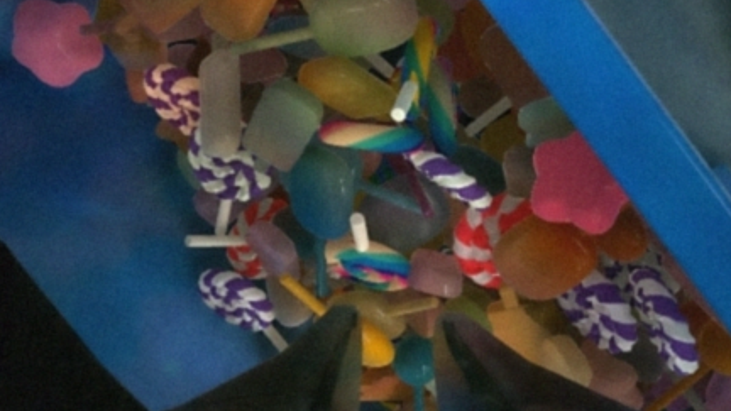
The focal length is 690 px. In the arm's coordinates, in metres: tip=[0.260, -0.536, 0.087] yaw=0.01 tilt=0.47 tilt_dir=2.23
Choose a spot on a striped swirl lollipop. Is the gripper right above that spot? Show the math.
Striped swirl lollipop: at (249, 308)
Where the gripper would land: (458, 195)
Error right in the image ≈ -0.058 m
Error up in the image ≈ -0.040 m
Image right, in the arm's axes = (cos(yaw), sin(yaw)) = (cos(0.01), sin(0.01)) = (1.000, 0.010)
Image up, in the arm's axes = (-sin(yaw), cos(yaw)) = (-0.010, 1.000)
Move = error right · image right + error up · image up = -0.058 · (1.000, 0.010) + (-0.040) · (-0.010, 1.000) = (-0.058, -0.041) m
New position = tip + move = (0.260, -0.536) + (-0.058, -0.041) = (0.202, -0.577) m
Distance to move = √((-0.058)² + (-0.041)²) = 0.071 m
Lined up (within 0.02 m)? 0.071 ≥ 0.02, so no
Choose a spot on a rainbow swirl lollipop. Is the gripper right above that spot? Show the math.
Rainbow swirl lollipop: at (386, 274)
Where the gripper would land: (458, 195)
Error right in the image ≈ -0.017 m
Error up in the image ≈ -0.021 m
Image right, in the arm's axes = (cos(yaw), sin(yaw)) = (cos(0.01), sin(0.01)) = (1.000, 0.010)
Image up, in the arm's axes = (-sin(yaw), cos(yaw)) = (-0.010, 1.000)
Move = error right · image right + error up · image up = -0.017 · (1.000, 0.010) + (-0.021) · (-0.010, 1.000) = (-0.017, -0.021) m
New position = tip + move = (0.260, -0.536) + (-0.017, -0.021) = (0.243, -0.557) m
Distance to move = √((-0.017)² + (-0.021)²) = 0.027 m
Lined up (within 0.02 m)? 0.027 ≥ 0.02, so no
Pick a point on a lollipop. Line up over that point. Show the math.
Lollipop: at (349, 26)
Where the gripper would land: (458, 195)
Error right in the image ≈ -0.023 m
Error up in the image ≈ 0.042 m
Image right, in the arm's axes = (cos(yaw), sin(yaw)) = (cos(0.01), sin(0.01)) = (1.000, 0.010)
Image up, in the arm's axes = (-sin(yaw), cos(yaw)) = (-0.010, 1.000)
Move = error right · image right + error up · image up = -0.023 · (1.000, 0.010) + 0.042 · (-0.010, 1.000) = (-0.023, 0.042) m
New position = tip + move = (0.260, -0.536) + (-0.023, 0.042) = (0.237, -0.494) m
Distance to move = √((-0.023)² + 0.042²) = 0.048 m
Lined up already (within 0.02 m)? 0.048 ≥ 0.02, so no
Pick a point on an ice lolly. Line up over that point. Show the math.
Ice lolly: at (217, 70)
Where the gripper would land: (458, 195)
Error right in the image ≈ -0.060 m
Error up in the image ≈ 0.030 m
Image right, in the arm's axes = (cos(yaw), sin(yaw)) = (cos(0.01), sin(0.01)) = (1.000, 0.010)
Image up, in the arm's axes = (-sin(yaw), cos(yaw)) = (-0.010, 1.000)
Move = error right · image right + error up · image up = -0.060 · (1.000, 0.010) + 0.030 · (-0.010, 1.000) = (-0.060, 0.029) m
New position = tip + move = (0.260, -0.536) + (-0.060, 0.029) = (0.200, -0.507) m
Distance to move = √((-0.060)² + 0.029²) = 0.067 m
Lined up already (within 0.02 m)? 0.067 ≥ 0.02, so no
